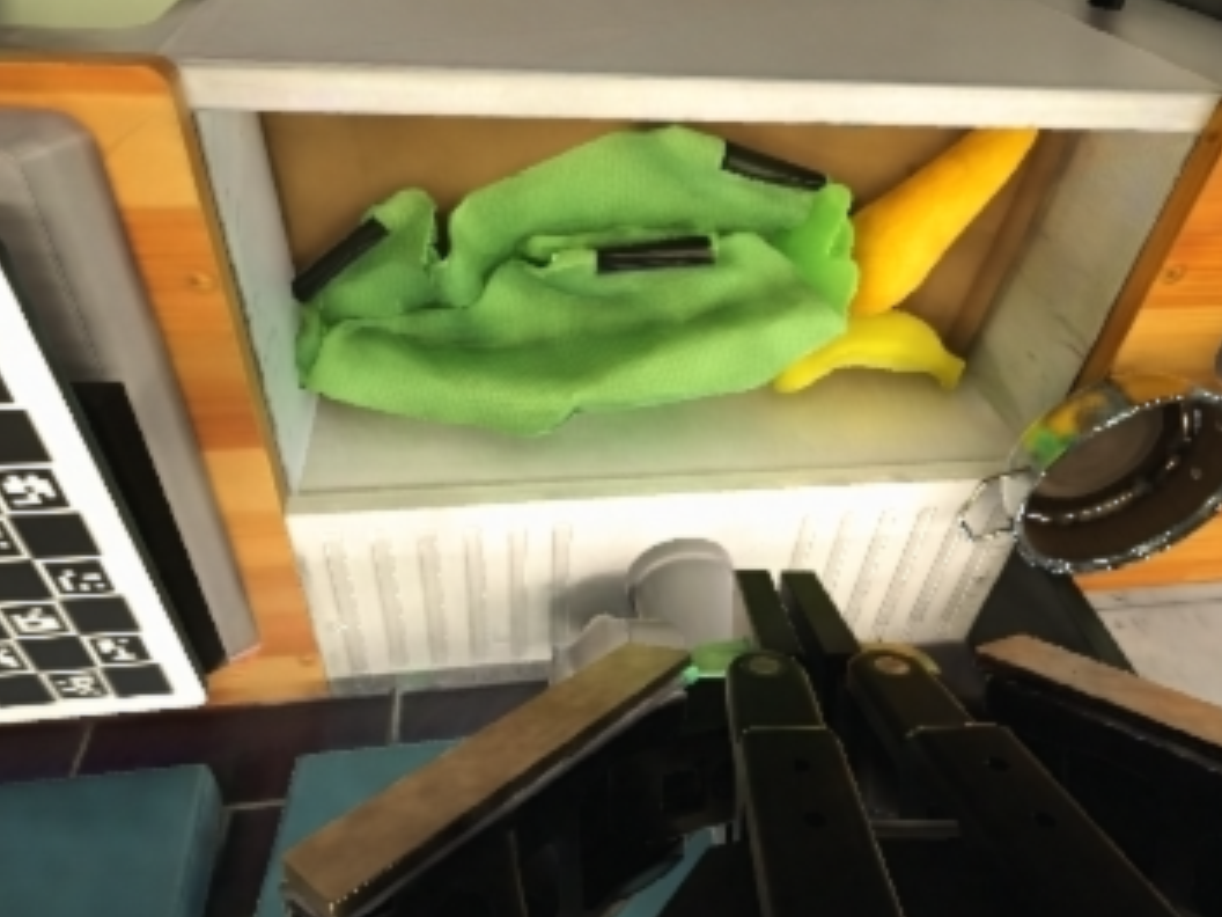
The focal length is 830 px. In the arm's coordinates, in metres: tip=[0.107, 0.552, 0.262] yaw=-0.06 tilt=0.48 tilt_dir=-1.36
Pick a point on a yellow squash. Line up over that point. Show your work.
Yellow squash: pixel (886, 248)
Where the gripper would land: (616, 183)
Gap right in the picture ≈ 0.107 m
Gap up in the picture ≈ -0.022 m
Picture right, in the arm's axes = (cos(yaw), sin(yaw)) = (cos(-0.06), sin(-0.06)) = (0.998, -0.060)
Picture up, in the arm's axes = (-sin(yaw), cos(yaw)) = (0.060, 0.998)
Move = gap right * picture right + gap up * picture up = 0.107 * (0.998, -0.060) + (-0.022) * (0.060, 0.998) = (0.105, -0.028) m
New position = tip + move = (0.107, 0.552) + (0.105, -0.028) = (0.212, 0.524) m
Length of the move = sqrt(0.105^2 + (-0.028)^2) = 0.109 m
Lined up already (within 0.02 m)? 0.109 >= 0.02, so no
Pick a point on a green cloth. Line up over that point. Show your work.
Green cloth: pixel (682, 283)
Where the gripper would land: (616, 183)
Gap right in the picture ≈ 0.026 m
Gap up in the picture ≈ -0.039 m
Picture right, in the arm's axes = (cos(yaw), sin(yaw)) = (cos(-0.06), sin(-0.06)) = (0.998, -0.060)
Picture up, in the arm's axes = (-sin(yaw), cos(yaw)) = (0.060, 0.998)
Move = gap right * picture right + gap up * picture up = 0.026 * (0.998, -0.060) + (-0.039) * (0.060, 0.998) = (0.024, -0.040) m
New position = tip + move = (0.107, 0.552) + (0.024, -0.040) = (0.131, 0.512) m
Length of the move = sqrt(0.024^2 + (-0.040)^2) = 0.047 m
Lined up already (within 0.02 m)? 0.047 >= 0.02, so no
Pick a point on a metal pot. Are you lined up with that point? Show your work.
Metal pot: pixel (1067, 519)
Where the gripper would land: (616, 183)
Gap right in the picture ≈ 0.199 m
Gap up in the picture ≈ -0.137 m
Picture right, in the arm's axes = (cos(yaw), sin(yaw)) = (cos(-0.06), sin(-0.06)) = (0.998, -0.060)
Picture up, in the arm's axes = (-sin(yaw), cos(yaw)) = (0.060, 0.998)
Move = gap right * picture right + gap up * picture up = 0.199 * (0.998, -0.060) + (-0.137) * (0.060, 0.998) = (0.190, -0.149) m
New position = tip + move = (0.107, 0.552) + (0.190, -0.149) = (0.297, 0.403) m
Length of the move = sqrt(0.190^2 + (-0.149)^2) = 0.241 m
Lined up (within 0.02 m)? 0.241 >= 0.02, so no
